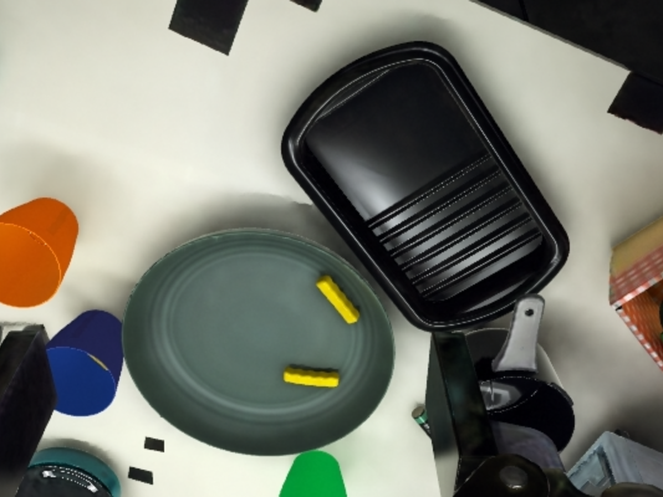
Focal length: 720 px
Relative to the camera, the point at <508, 321> sits at a depth of 67 centimeters.
The grey round plate at pixel <222, 342> lies at roughly 69 centimeters from the camera.
The estimated distance from the grey round plate at pixel <222, 342> to the black baking tray at pixel <389, 186> is 22 centimeters.
Of the two, the point at <464, 409> and the point at <622, 254>, the one nearest the camera is the point at <464, 409>.
